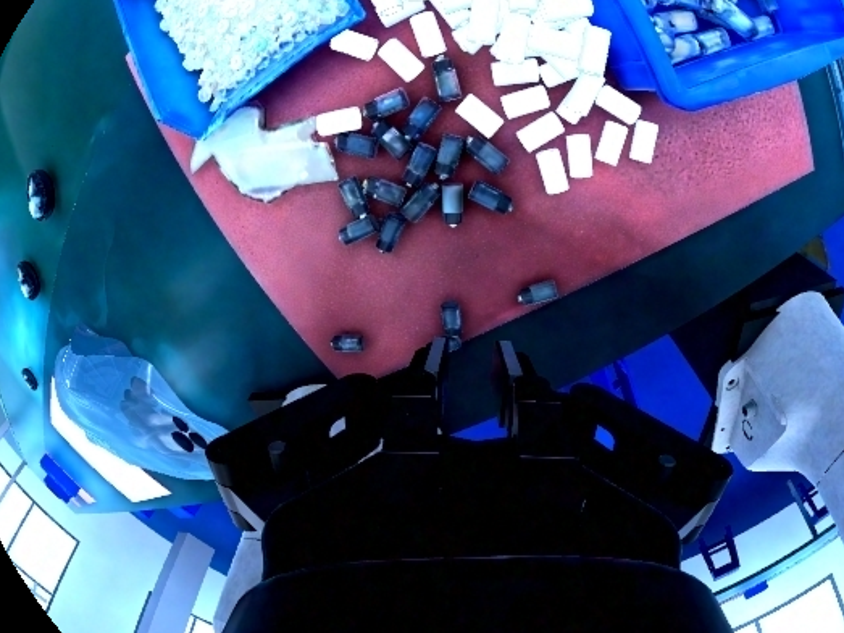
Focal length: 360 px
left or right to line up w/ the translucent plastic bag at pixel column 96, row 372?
Left.
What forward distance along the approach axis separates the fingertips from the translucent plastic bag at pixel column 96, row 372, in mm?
Around 58 millimeters.
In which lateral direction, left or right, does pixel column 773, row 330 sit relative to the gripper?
Right.
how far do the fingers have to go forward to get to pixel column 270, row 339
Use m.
Around 0.11 meters.
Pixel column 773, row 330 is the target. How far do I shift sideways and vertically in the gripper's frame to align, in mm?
Right 275 millimeters; down 20 millimeters.
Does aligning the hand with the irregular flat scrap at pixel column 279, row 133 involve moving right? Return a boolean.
False
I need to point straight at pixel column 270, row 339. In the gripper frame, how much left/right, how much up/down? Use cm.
Left 17 centimeters; down 4 centimeters.
